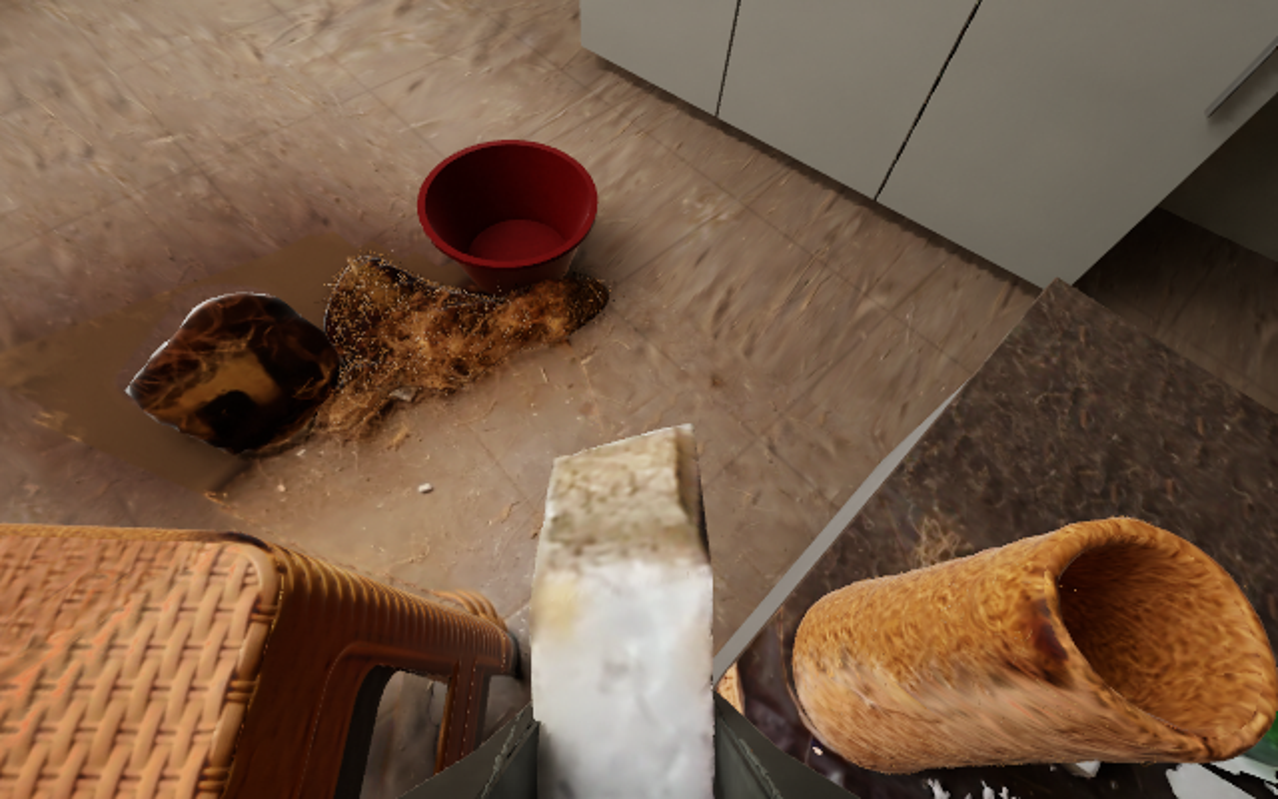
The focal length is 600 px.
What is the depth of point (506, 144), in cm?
110.8
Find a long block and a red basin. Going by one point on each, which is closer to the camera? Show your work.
Long block: pixel (636, 588), depth ≈ 11.2 cm
Red basin: pixel (508, 192), depth ≈ 117.1 cm
Compare the depths: 11.2 < 117.1
Closer to the camera: long block
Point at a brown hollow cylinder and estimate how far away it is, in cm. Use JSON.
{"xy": [945, 640], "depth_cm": 25.3}
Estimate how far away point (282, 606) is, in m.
0.31
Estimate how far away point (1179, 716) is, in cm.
21.1
